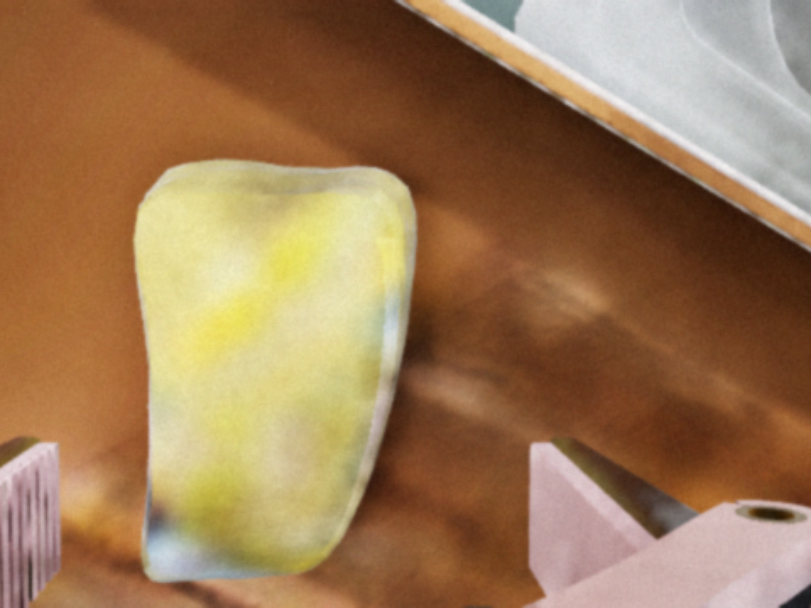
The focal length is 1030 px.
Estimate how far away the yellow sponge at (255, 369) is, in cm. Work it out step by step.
Real size ≈ 5.7 cm
Edge pixels: (148, 372), (400, 366)
Apparent size = √((400 - 148)² + (372 - 366)²) = 252 px
Depth = focal length · real size / apparent size = 1030 · 5.7 / 252 = 23.3 cm
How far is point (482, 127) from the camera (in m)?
0.24
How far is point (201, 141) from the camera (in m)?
0.24
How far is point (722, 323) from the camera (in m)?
0.25
